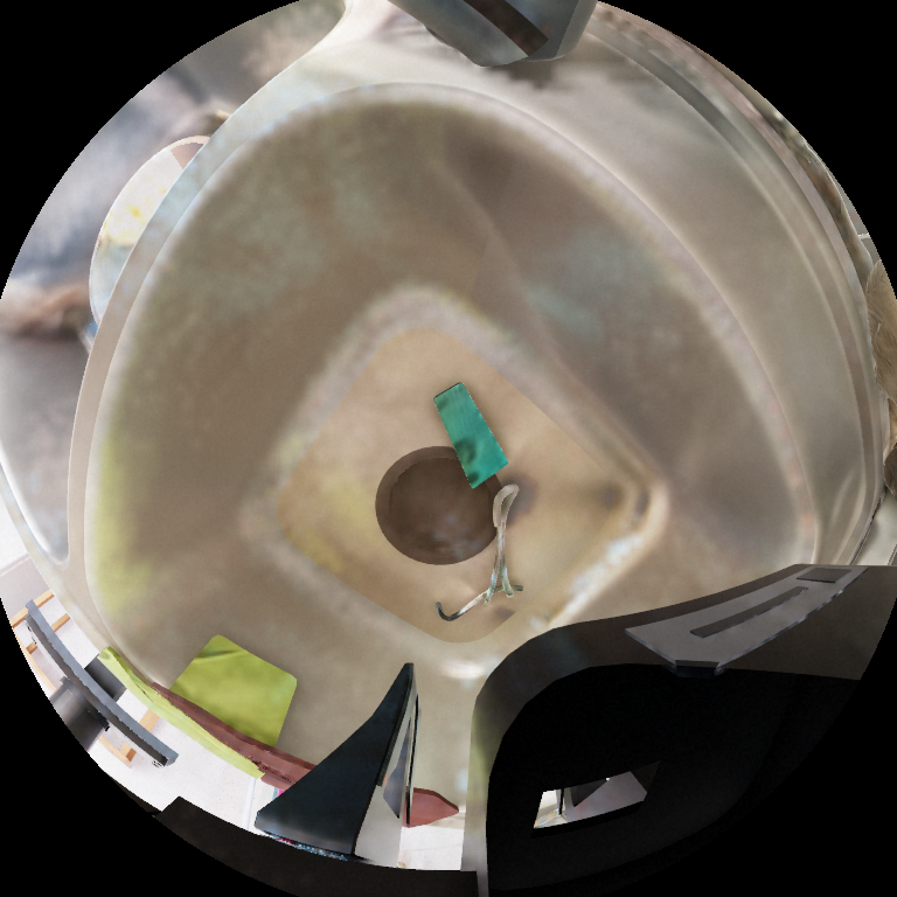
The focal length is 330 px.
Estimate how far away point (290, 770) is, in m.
0.10
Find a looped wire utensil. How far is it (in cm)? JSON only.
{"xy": [502, 513], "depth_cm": 23.9}
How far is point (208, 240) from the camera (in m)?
0.07
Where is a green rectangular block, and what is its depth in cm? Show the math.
Pixel: (473, 449)
Opposite edges: (447, 389), (490, 476)
Size in the image = sqrt((490 - 447)^2 + (476 - 389)^2) = 97 px
Actual size: about 6.8 cm
Distance = focal length * actual size / size in the image = 330 * 6.8 / 97 = 23.1 cm
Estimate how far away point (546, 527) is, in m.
0.25
